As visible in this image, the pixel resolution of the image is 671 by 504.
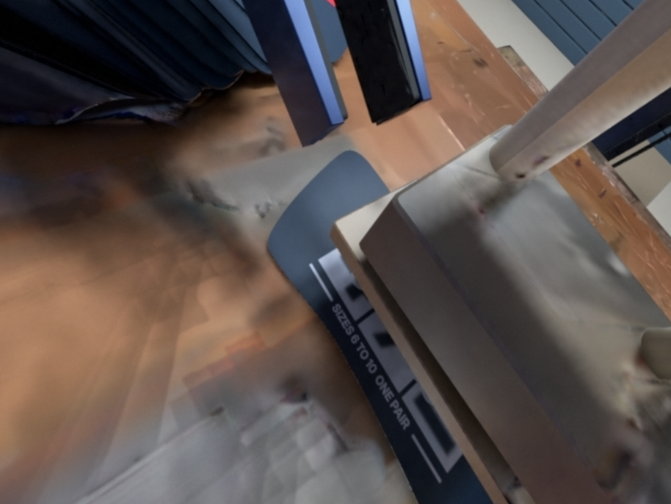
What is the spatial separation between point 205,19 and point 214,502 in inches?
9.27

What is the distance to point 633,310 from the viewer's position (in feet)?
0.21

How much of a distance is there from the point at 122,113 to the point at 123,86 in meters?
0.02

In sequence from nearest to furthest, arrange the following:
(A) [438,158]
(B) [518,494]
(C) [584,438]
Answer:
(C) [584,438] → (B) [518,494] → (A) [438,158]

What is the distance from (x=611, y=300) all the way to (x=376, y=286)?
0.201 ft

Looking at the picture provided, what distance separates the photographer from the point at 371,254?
8.6 centimetres

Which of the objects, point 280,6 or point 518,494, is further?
point 518,494

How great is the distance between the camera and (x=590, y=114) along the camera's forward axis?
0.05 meters

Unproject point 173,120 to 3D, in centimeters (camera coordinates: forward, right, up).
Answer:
(17.2, -8.9, 7.7)

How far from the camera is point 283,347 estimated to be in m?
0.15

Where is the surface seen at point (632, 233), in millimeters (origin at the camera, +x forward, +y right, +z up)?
(206, 235, 16)

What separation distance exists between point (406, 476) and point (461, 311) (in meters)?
0.11

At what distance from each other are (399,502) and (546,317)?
4.81 inches

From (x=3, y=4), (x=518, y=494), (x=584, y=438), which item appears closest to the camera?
(x=584, y=438)

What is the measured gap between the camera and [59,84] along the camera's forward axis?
147mm

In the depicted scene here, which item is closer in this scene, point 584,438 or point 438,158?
point 584,438

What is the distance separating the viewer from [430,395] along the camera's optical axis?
3.96 inches

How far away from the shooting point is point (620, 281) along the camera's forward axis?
0.07 meters

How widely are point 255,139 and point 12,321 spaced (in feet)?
0.43

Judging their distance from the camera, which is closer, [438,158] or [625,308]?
[625,308]

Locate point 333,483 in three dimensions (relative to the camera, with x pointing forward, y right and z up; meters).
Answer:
(0.135, 0.002, -0.096)

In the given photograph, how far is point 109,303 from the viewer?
0.14m

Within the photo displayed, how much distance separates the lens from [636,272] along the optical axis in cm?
19.5
